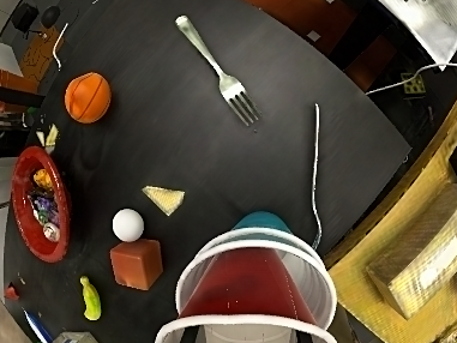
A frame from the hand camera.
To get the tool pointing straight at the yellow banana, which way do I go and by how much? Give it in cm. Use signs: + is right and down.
-26.5, 16.5
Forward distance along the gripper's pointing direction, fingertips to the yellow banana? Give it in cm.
13.0
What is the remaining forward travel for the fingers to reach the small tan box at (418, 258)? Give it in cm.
7.8
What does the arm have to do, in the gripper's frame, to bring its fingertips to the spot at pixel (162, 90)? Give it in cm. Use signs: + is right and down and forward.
-10.6, -16.7, 16.0
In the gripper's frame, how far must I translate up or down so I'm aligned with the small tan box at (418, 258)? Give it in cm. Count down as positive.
1.5
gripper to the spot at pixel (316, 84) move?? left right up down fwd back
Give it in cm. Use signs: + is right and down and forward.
7.6, -17.0, 15.5
